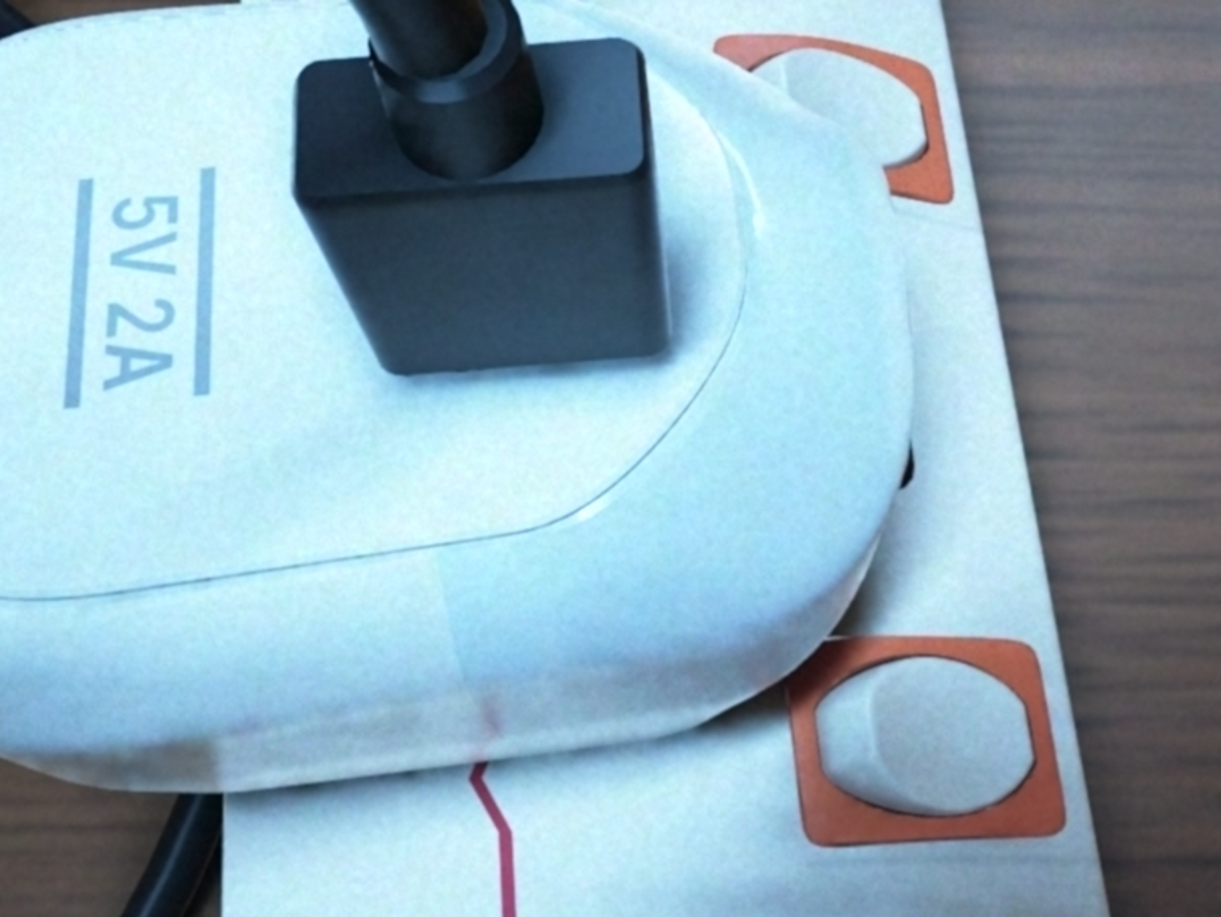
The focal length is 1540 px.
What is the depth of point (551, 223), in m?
0.07
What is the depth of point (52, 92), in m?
0.09
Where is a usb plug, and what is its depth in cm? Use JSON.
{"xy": [479, 213], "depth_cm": 6.8}
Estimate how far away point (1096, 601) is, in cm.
14.2
